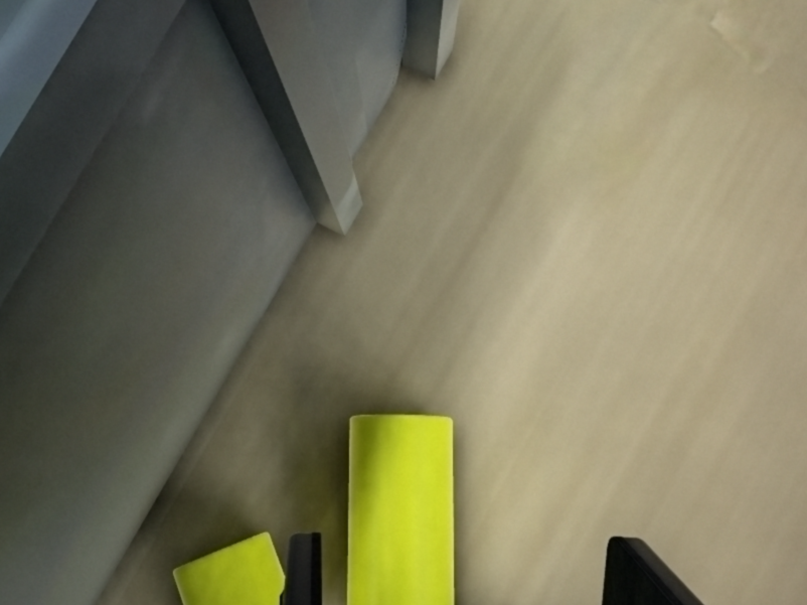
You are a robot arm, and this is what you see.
To grasp the long yellow block at x=380, y=501, the jaws have to slide left.
The lateral and vertical move bringing the gripper in line with the spot at x=161, y=303 is 0.063 m to the left and 0.053 m up.
The straight-line distance between the gripper tips and the spot at x=230, y=137 is 0.100 m.
The approach depth from the fingertips to the long yellow block at x=380, y=501 is about 0.048 m.
From the viewpoint of this photo, the spot at x=161, y=303 is 0.172 m away.
